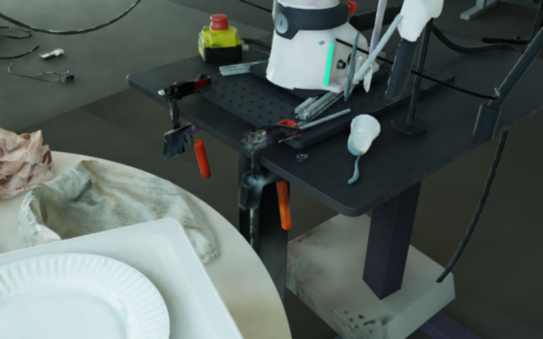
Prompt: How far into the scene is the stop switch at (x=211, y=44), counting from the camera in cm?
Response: 118.7

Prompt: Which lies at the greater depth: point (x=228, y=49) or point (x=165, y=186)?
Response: point (x=228, y=49)

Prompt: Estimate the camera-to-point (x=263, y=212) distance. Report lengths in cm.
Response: 109.0

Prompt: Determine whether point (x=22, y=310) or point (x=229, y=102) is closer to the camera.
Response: point (x=22, y=310)

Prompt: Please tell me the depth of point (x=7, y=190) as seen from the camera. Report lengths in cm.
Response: 96.4

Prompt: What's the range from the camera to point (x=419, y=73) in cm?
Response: 87.0

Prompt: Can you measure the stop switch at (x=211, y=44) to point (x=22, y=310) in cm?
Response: 75.6

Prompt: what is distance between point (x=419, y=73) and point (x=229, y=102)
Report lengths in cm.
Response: 32.4

